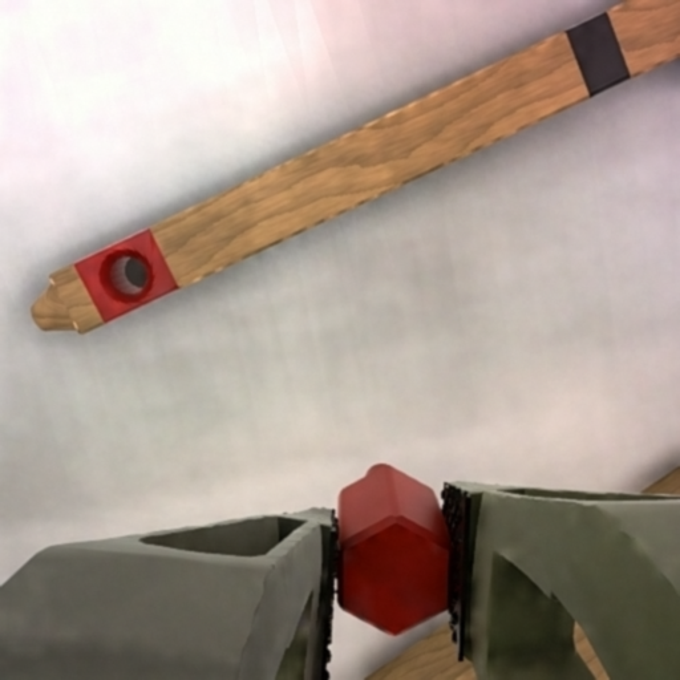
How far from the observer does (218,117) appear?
7.44 inches

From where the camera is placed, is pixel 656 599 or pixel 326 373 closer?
pixel 656 599

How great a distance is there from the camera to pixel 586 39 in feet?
0.54

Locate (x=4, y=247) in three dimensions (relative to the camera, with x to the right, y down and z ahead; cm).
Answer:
(-8.9, -2.5, 19.5)

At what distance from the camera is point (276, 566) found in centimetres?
6.4

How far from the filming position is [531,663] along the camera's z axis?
9.4 cm

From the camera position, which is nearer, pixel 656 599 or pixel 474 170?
pixel 656 599

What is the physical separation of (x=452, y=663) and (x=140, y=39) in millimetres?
183

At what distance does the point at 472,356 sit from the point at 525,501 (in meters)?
0.12

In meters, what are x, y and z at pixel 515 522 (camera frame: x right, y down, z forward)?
(0.020, 0.021, 0.083)

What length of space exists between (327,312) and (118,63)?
8.3 cm

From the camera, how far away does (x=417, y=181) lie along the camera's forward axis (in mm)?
192

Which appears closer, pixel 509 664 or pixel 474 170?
pixel 509 664

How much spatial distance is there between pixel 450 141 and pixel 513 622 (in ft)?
0.36

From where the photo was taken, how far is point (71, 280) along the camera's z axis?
17.2cm

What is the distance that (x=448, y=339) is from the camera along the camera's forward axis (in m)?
0.20

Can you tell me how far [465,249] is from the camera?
7.71 inches
